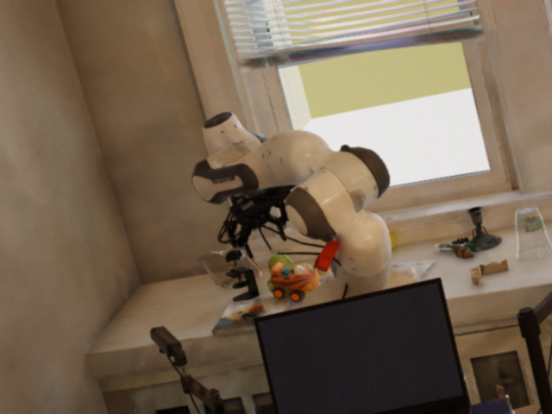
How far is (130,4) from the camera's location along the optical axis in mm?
4690

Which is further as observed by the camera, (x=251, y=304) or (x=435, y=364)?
(x=251, y=304)

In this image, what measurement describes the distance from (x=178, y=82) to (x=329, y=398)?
53.28 inches

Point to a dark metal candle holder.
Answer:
(479, 241)

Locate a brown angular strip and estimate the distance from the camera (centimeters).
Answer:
[502, 266], 431.5 centimeters

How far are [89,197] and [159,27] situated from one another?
0.46 m

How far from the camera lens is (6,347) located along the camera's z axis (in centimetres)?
410.0

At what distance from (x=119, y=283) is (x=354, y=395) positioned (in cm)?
131.2

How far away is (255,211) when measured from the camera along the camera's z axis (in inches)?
160.16

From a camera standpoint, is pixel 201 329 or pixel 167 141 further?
pixel 167 141

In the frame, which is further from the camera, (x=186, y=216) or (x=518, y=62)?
(x=186, y=216)

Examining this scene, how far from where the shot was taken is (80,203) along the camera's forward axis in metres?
4.64

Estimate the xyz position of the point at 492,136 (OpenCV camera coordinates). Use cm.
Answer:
(52.7, -17.2, 461.3)

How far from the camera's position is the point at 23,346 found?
4183 mm

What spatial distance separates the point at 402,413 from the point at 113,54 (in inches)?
60.34

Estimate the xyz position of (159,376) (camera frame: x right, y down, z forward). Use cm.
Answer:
(-27.8, 40.3, 449.3)

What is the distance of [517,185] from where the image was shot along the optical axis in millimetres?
4626

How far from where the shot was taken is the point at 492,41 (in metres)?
4.49

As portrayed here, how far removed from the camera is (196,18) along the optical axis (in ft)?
15.19

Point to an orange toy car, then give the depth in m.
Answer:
(296, 282), 4.463 m
